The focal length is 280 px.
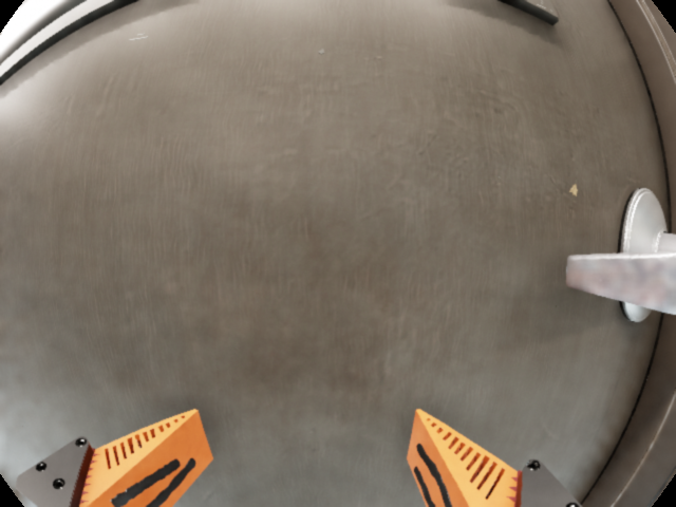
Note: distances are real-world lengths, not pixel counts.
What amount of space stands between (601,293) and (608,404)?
149mm

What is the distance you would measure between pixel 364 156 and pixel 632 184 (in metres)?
0.178

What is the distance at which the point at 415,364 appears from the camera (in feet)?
0.321

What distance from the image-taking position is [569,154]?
0.096 meters

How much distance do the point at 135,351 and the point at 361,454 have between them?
0.108 meters

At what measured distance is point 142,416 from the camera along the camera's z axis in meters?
0.093

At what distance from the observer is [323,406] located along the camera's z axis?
3.82 inches

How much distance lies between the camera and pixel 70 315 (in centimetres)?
8.8

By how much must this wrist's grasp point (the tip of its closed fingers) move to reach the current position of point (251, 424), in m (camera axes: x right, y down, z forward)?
(-0.022, 0.005, 0.013)

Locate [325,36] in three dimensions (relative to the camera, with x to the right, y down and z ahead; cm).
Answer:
(-0.5, -8.7, 8.7)

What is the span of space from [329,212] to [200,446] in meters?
0.096

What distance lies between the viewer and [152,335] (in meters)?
0.091

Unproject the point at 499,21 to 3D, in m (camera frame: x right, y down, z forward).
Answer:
(0.083, -0.119, 0.090)

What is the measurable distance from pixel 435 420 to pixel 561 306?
85mm

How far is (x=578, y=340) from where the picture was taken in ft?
0.340

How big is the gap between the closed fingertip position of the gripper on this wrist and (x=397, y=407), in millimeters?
41

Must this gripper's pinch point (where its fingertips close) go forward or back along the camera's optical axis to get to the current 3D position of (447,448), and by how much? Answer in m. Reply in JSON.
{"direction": "back", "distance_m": 0.023}

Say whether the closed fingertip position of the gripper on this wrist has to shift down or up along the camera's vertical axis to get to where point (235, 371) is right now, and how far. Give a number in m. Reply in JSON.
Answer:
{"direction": "up", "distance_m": 0.021}

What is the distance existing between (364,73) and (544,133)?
86mm

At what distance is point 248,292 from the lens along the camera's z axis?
93 millimetres

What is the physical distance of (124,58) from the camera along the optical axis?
0.267 feet

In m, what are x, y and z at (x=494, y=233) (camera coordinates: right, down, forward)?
(0.061, -0.008, 0.096)
